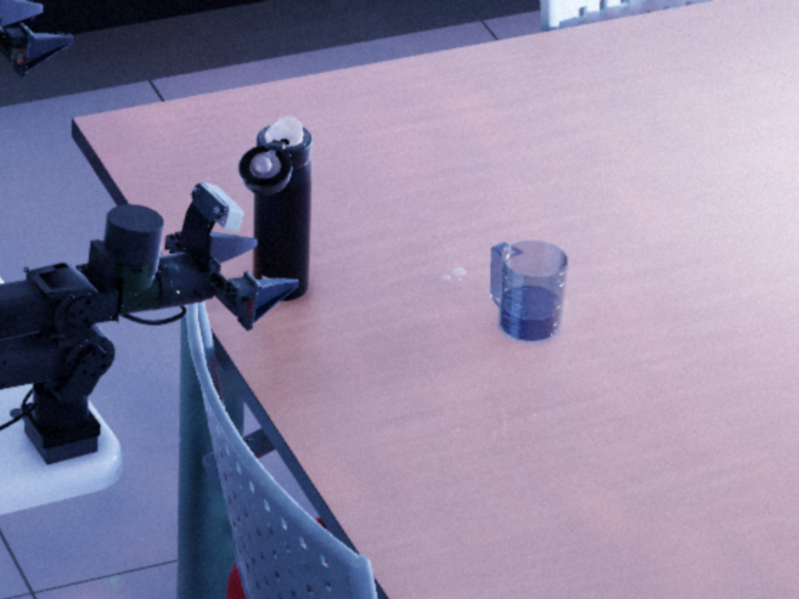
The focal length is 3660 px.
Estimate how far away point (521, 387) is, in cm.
413.0
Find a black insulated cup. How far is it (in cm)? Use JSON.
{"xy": [291, 164], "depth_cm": 410.0}
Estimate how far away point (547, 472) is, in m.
4.01
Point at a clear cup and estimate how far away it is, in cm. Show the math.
Position in the image: (530, 320)
Edge pixels: (529, 239), (529, 345)
Span in the image = 345 − 239 = 106 px
True span ≈ 12.1 cm
Depth = focal length × true span ÷ span in the image = 3660 × 12.1 ÷ 106 = 417.8 cm
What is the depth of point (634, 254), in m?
4.35
